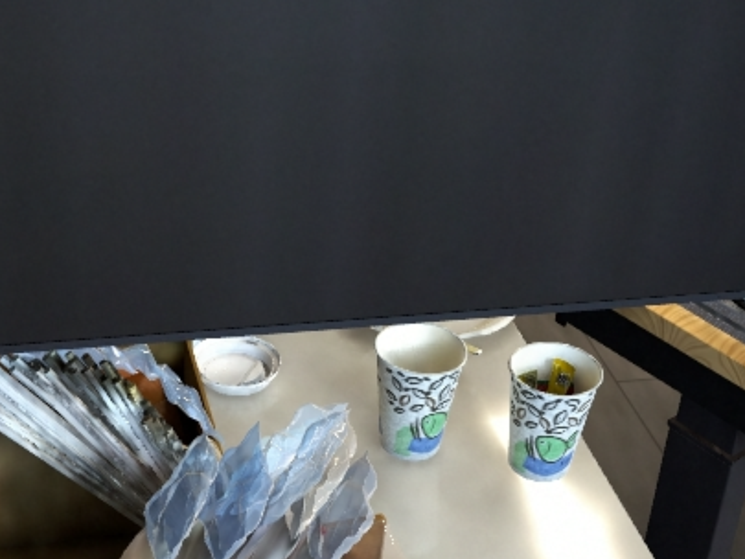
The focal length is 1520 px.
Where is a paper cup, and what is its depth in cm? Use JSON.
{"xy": [543, 451], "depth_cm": 143.4}
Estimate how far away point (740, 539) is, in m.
2.713
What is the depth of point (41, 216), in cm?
53.1
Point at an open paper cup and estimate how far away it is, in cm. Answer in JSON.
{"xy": [420, 357], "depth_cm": 149.0}
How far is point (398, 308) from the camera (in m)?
0.586
